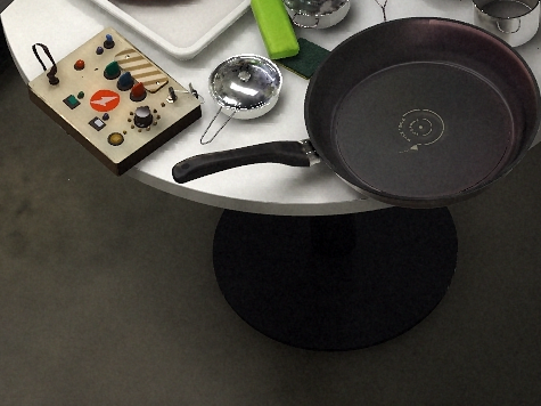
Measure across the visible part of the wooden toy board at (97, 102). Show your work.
Actual size ≈ 15.5 cm
Edge pixels: (70, 134), (142, 52)
Size in the image = √((142 − 70)² + (134 − 52)²) = 109 px
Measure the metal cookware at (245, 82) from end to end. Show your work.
Actual size ≈ 9.5 cm
Edge pixels: (209, 82), (280, 82)
Size in the image = 280 − 209 = 71 px
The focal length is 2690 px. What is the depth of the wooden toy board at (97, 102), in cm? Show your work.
Depth = focal length × actual size / size in the image = 2690 × 15.5 / 109 = 382.5 cm
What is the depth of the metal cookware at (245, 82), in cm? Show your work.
Depth = focal length × actual size / size in the image = 2690 × 9.5 / 71 = 359.9 cm
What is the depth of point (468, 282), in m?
4.326
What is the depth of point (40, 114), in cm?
461.8
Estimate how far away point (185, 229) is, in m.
4.440
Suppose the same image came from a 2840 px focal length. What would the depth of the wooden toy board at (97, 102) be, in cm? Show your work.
Depth = focal length × actual size / size in the image = 2840 × 15.5 / 109 = 403.9 cm
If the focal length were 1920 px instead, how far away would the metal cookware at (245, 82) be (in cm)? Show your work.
Depth = focal length × actual size / size in the image = 1920 × 9.5 / 71 = 256.9 cm
